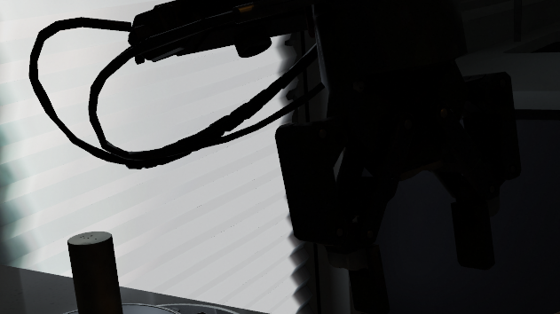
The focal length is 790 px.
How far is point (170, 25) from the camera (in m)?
0.411
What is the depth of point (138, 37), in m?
0.409
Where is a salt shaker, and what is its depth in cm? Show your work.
Location: (97, 263)
Opposite edges: (75, 294), (119, 288)
Span in pixels = √((119 - 75)² + (294 - 288)²) = 44 px
Physical span ≈ 3.1 cm
Distance from the camera = focal length · physical span / span in pixels = 790 · 3.1 / 44 = 55.7 cm
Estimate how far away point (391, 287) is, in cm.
193.3
